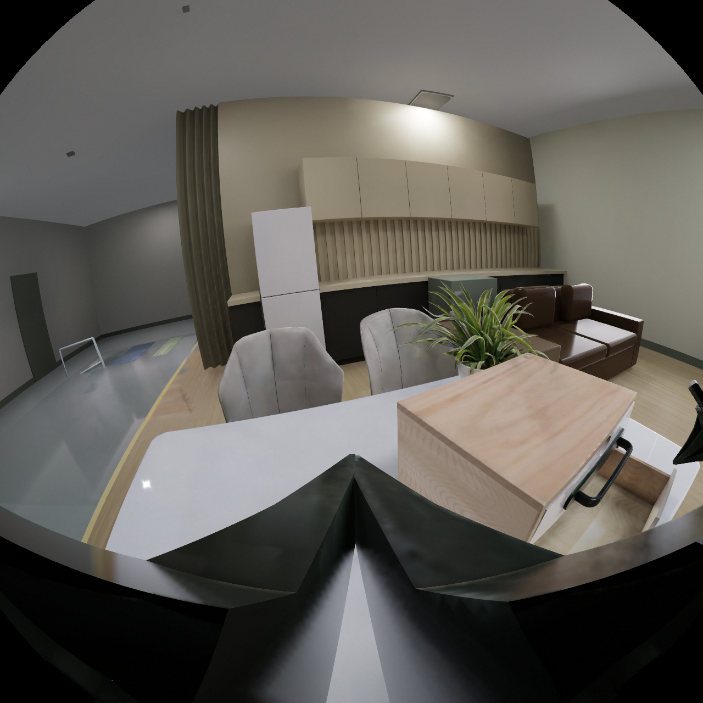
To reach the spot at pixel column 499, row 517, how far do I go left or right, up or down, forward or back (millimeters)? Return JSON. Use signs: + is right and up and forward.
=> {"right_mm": 163, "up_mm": -165, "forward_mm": 179}
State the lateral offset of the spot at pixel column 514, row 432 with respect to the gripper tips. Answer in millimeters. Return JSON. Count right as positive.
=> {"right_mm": 202}
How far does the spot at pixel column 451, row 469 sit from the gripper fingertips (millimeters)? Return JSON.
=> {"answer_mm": 314}
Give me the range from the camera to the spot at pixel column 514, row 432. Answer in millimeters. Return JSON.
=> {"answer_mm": 328}
